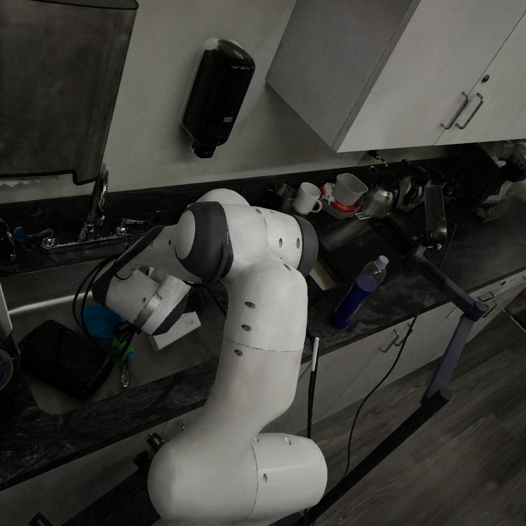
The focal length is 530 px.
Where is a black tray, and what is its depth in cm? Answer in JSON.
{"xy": [58, 356], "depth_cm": 128.0}
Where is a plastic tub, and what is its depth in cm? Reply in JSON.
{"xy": [355, 189], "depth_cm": 200.8}
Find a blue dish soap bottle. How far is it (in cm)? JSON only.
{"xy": [341, 315], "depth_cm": 151.4}
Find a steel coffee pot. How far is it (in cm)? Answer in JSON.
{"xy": [388, 196], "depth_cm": 202.0}
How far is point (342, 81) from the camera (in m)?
1.276
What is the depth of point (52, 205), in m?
1.357
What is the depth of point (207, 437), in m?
0.679
